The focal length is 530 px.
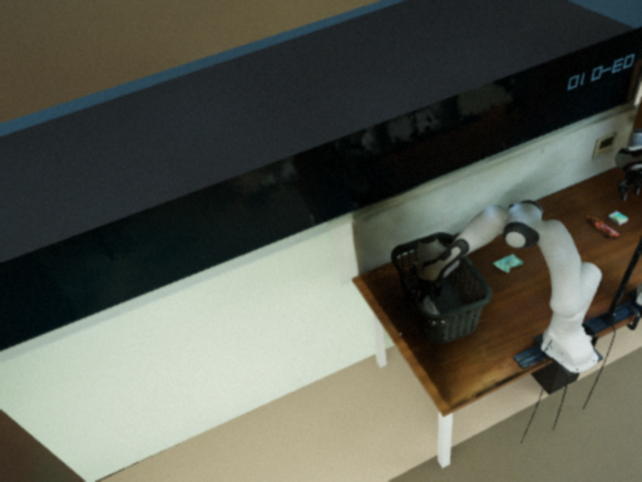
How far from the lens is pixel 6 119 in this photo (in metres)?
1.609

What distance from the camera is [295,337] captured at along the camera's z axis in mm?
2787

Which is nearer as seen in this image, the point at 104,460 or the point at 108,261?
the point at 108,261

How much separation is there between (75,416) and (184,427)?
60.4cm

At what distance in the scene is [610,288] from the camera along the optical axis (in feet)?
7.876

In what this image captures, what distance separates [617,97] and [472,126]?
2.842ft

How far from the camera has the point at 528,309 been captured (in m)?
2.384

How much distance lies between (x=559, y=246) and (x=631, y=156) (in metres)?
0.652

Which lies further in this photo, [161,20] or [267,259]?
[267,259]

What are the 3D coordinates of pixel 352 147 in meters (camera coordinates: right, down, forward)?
(0.132, -0.386, 2.202)

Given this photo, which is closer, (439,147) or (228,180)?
(228,180)

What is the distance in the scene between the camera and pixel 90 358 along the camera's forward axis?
7.594 ft

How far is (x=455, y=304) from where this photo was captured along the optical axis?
242.7 centimetres

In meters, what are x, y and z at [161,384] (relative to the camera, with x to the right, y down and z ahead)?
(-0.782, 0.702, 2.606)

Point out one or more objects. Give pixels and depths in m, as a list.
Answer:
- grey plastic basket [445, 301]: 2.445 m

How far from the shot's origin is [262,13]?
5.604ft

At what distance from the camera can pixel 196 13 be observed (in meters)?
1.630

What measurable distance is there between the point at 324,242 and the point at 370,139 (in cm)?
51.8
